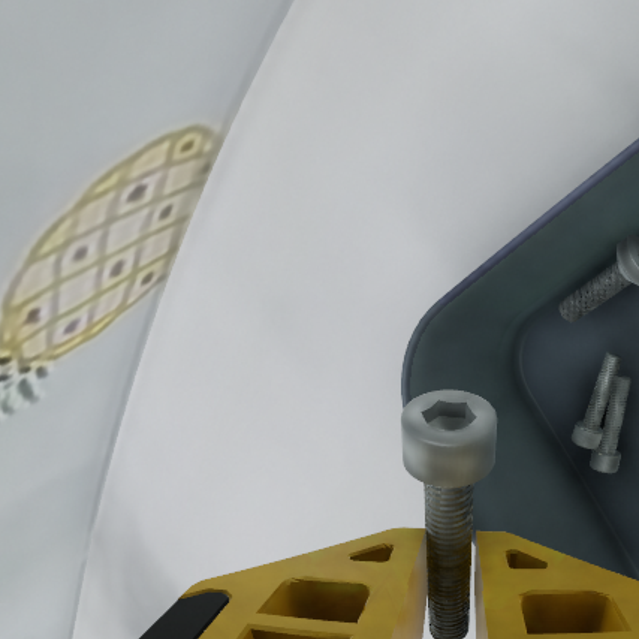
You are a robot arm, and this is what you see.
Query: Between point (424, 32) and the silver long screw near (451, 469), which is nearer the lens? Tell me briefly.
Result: Going with the silver long screw near (451, 469).
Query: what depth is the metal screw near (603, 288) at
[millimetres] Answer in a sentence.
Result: I'd say 138 mm.
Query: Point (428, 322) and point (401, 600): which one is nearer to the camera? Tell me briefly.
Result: Looks like point (401, 600).
